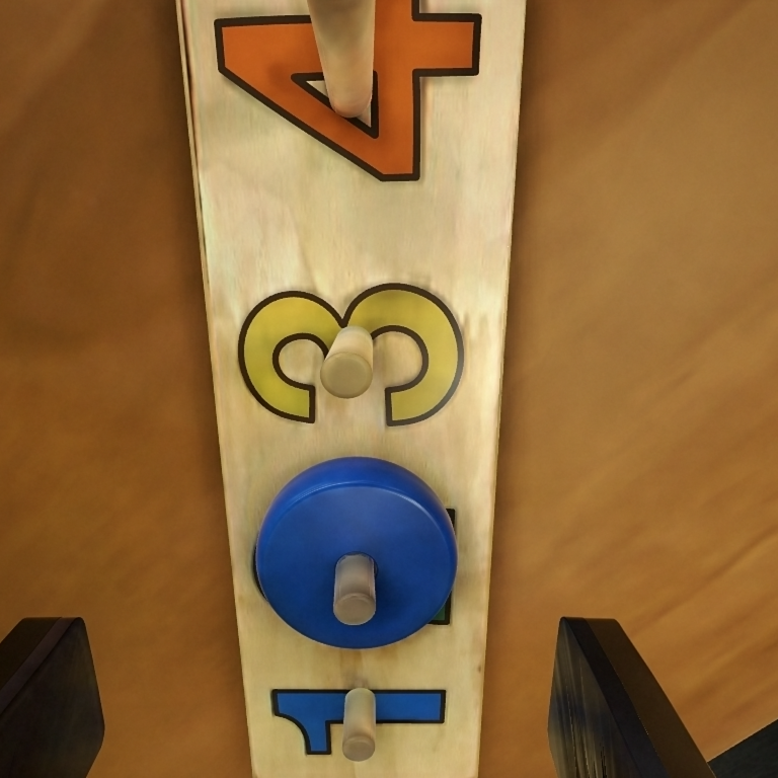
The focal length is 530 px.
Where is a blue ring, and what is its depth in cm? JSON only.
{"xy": [299, 541], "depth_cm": 9.6}
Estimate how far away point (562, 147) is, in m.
0.098
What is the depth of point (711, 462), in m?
0.116
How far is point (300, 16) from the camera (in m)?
0.082
